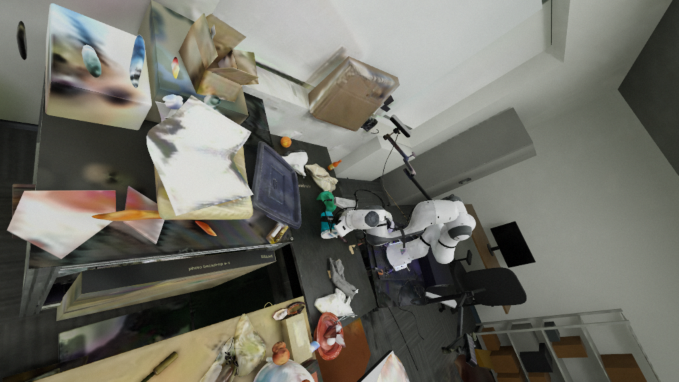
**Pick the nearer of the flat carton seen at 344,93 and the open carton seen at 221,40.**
The open carton

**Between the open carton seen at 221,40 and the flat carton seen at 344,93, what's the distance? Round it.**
0.9m

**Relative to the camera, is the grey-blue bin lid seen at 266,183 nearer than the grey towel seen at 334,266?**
Yes

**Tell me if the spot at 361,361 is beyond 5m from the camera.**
No

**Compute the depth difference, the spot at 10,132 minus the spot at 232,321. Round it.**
0.3m

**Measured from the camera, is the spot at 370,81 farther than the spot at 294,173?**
Yes

